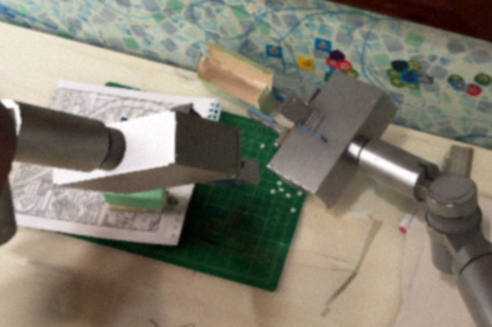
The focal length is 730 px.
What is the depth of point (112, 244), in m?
0.824
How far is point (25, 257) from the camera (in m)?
0.808
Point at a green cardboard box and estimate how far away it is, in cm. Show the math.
Pixel: (246, 77)
Endpoints: (197, 59), (275, 98)
Size in pixels = √((275 − 197)² + (98 − 59)²) = 87 px
Real size ≈ 11.1 cm
Distance = focal length × real size / size in pixels = 730 × 11.1 / 87 = 93.1 cm
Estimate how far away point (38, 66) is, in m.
0.973
